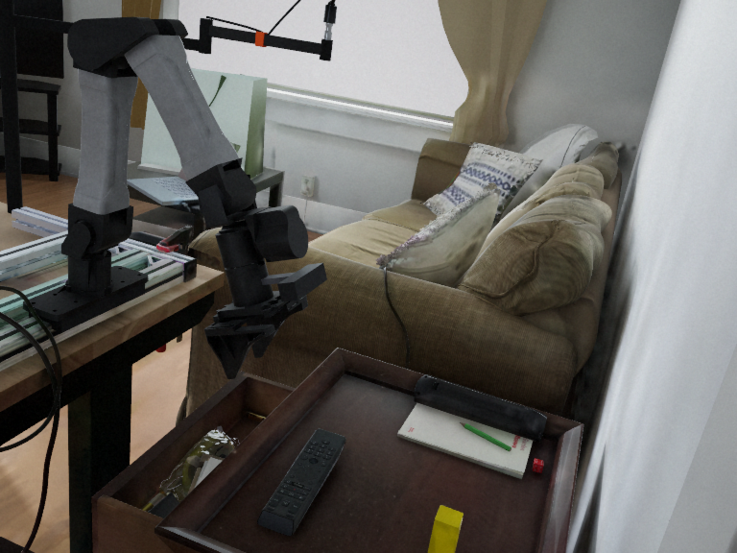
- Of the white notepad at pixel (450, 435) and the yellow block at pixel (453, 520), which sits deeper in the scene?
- the white notepad
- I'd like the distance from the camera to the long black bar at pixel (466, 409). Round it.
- 107 cm
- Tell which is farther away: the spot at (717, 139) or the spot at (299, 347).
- the spot at (299, 347)
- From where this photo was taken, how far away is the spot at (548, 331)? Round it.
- 134 cm
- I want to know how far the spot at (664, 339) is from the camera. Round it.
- 73 cm
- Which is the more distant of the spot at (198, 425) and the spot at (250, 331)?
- the spot at (198, 425)
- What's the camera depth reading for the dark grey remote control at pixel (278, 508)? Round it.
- 81 cm
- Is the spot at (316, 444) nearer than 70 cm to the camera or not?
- nope
